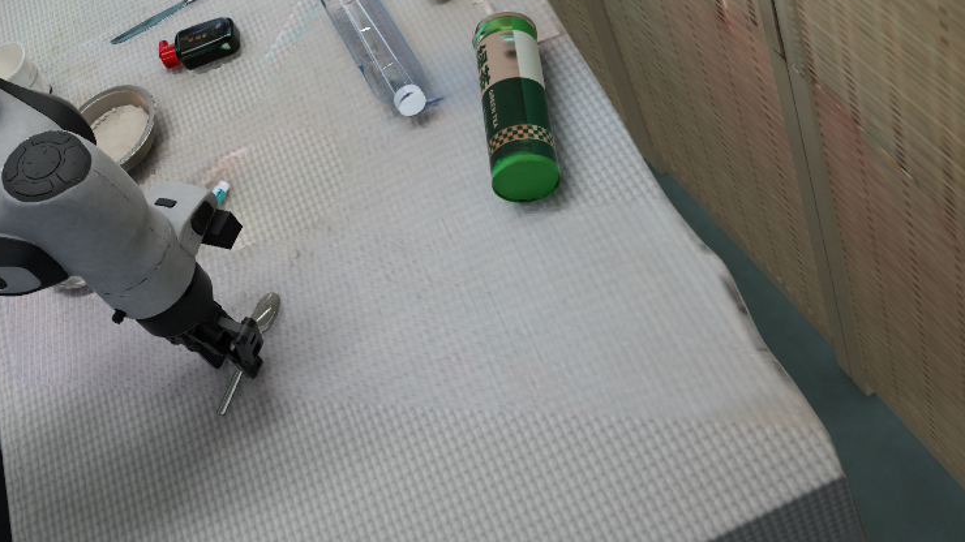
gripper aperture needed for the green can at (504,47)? 0.06 metres
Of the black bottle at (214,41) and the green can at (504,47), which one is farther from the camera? The black bottle
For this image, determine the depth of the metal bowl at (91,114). 1.49 metres
